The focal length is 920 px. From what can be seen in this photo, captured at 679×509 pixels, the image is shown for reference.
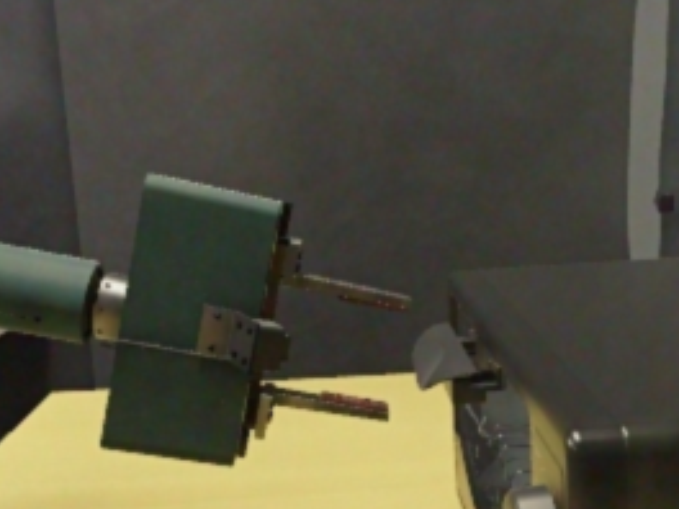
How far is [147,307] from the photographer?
501 millimetres

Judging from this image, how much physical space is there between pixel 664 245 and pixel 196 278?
1063 mm

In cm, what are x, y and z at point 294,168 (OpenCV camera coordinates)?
(-6.2, -12.0, 130.2)

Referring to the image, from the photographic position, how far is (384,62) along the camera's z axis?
1.29m

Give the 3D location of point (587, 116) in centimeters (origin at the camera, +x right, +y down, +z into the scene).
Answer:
(34.9, -19.3, 128.1)

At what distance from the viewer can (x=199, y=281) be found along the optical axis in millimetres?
502

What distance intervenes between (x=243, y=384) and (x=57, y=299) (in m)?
0.11

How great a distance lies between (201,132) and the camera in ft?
4.25

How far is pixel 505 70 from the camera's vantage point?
1.28 metres

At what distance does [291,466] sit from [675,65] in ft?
2.91

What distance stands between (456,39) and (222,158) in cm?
36.5

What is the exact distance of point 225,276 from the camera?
1.648 feet

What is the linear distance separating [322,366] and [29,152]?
0.62 meters

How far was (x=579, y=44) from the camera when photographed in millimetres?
1276

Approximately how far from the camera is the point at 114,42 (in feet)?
4.20

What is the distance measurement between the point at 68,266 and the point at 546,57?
928 mm

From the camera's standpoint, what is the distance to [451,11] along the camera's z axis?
1.28 metres

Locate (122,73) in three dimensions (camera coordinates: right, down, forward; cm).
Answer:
(-29.5, -24.6, 128.5)
